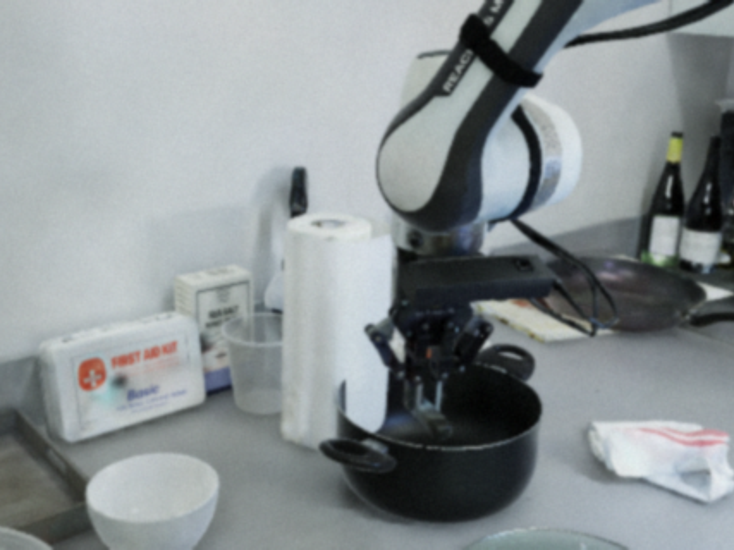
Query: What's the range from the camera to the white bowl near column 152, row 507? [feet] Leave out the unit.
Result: 3.2
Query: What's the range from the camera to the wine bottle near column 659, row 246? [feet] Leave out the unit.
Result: 6.4
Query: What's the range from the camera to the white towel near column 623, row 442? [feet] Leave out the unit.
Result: 3.6
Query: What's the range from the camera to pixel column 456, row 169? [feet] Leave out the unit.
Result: 2.1
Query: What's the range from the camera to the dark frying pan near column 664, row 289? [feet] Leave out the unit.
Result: 5.7
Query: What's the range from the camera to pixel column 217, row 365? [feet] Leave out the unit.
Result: 4.2
